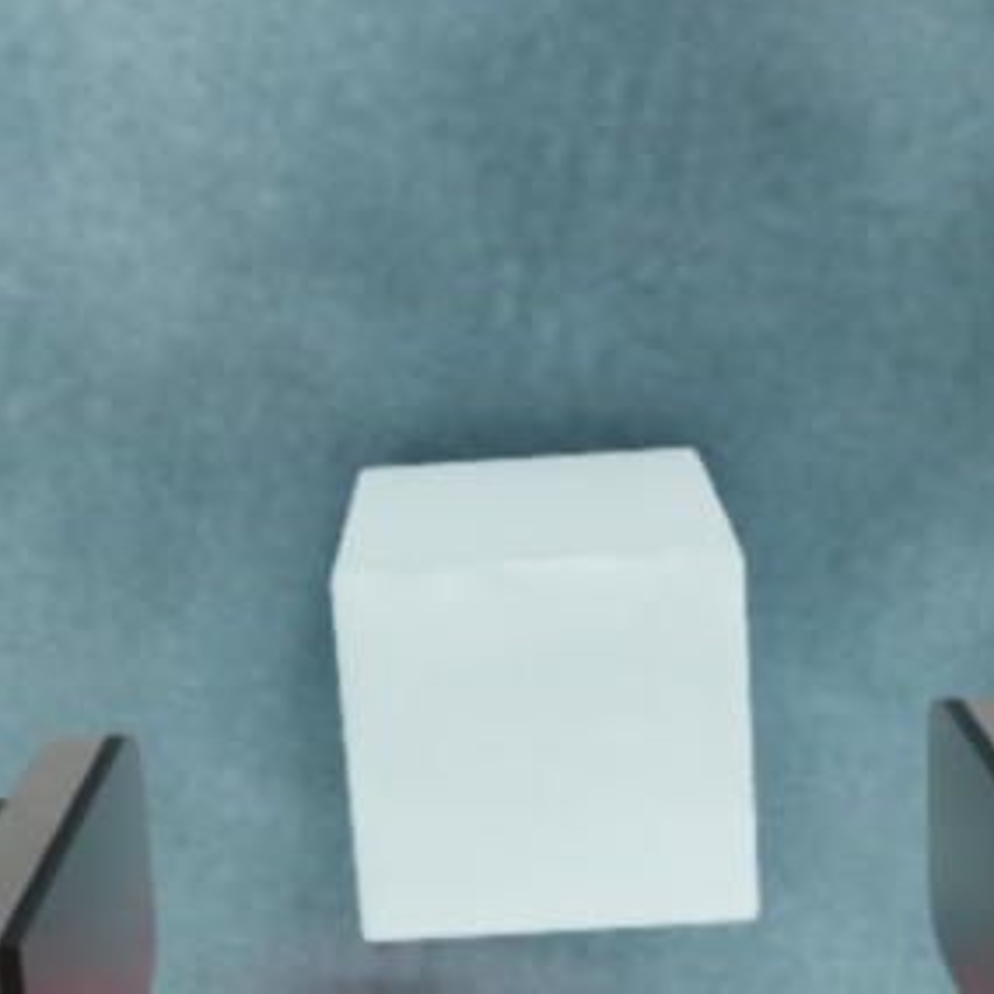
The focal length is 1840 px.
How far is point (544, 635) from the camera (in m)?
0.161
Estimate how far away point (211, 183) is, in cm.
19.1
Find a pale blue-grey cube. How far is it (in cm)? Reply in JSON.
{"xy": [617, 747], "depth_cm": 16.3}
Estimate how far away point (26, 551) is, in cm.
19.9
